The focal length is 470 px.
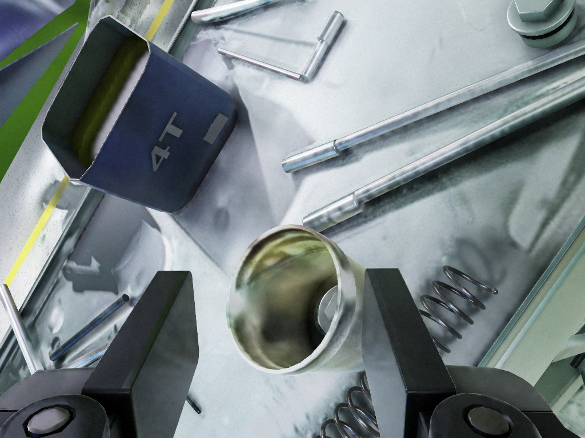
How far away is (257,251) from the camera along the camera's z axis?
32.2cm

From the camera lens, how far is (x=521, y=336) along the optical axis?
10.83 inches

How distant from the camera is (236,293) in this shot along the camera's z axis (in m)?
0.321

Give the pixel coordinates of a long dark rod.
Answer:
(113, 307)

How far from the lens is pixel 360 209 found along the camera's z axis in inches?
14.15

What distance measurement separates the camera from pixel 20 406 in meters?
0.062

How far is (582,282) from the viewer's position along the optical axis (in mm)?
298

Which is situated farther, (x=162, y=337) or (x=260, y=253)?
(x=260, y=253)

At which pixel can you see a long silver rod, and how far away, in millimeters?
[544, 106], 292 millimeters

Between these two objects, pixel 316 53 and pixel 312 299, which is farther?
pixel 316 53

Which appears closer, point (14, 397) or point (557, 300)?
point (14, 397)

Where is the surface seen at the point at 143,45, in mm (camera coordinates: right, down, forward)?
(-162, -189, 508)

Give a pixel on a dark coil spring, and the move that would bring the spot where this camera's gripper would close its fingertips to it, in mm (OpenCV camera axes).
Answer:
[455,308], offset (96, 31, 168)

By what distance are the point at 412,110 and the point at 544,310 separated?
168mm

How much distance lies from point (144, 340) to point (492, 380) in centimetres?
5.1

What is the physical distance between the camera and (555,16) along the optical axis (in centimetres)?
29.2

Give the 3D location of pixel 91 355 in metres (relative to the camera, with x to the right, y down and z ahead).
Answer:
(-0.229, 0.155, 0.533)

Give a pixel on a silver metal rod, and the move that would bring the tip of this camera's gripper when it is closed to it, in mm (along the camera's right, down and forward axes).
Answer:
(310, 157), offset (18, -74, 306)

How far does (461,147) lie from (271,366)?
19.2 centimetres

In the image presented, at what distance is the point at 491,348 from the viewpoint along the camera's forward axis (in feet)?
0.867

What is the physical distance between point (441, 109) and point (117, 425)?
1.091ft
